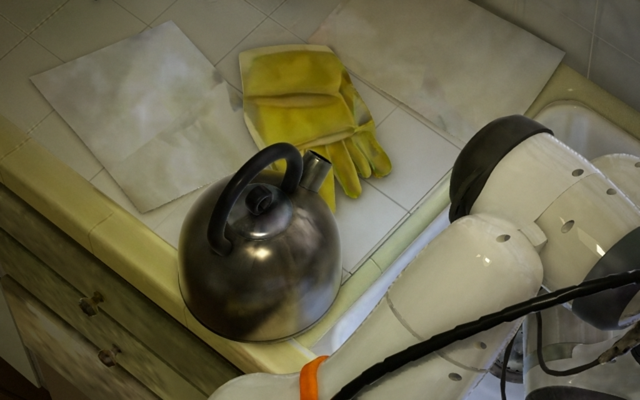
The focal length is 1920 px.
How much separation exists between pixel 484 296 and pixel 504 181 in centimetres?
11.9

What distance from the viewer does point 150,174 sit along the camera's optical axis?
234.1 centimetres

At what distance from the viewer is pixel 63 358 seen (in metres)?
2.773

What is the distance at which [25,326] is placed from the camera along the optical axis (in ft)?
9.175

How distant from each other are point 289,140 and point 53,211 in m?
0.299

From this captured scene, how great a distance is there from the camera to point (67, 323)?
267.5 centimetres

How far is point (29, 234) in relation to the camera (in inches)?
97.49

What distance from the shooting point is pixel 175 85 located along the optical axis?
7.918ft

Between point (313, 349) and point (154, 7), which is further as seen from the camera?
point (154, 7)

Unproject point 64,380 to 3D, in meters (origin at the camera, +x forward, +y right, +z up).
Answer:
(2.909, -0.388, -0.274)

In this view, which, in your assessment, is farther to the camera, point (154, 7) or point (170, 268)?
point (154, 7)

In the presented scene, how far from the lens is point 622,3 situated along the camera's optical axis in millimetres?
2228

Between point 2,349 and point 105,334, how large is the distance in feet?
1.936

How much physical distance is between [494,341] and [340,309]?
66.8cm

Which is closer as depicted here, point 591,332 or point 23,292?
point 591,332

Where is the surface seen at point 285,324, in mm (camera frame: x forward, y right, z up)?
(2181, -39, -141)

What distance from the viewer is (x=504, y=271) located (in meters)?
1.570
